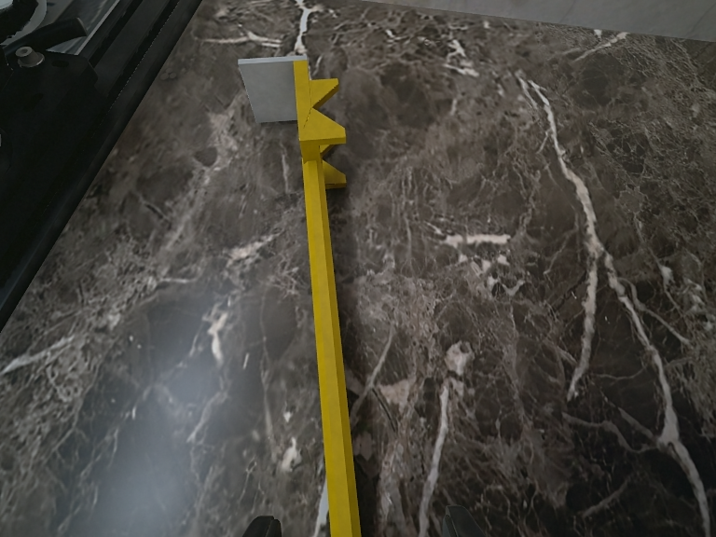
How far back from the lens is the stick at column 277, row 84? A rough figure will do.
8 inches.

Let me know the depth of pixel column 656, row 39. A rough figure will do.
11 inches.

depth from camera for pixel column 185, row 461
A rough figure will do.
6 inches.

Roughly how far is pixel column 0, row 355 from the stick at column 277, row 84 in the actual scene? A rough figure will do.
8 inches.

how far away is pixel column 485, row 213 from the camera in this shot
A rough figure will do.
8 inches.

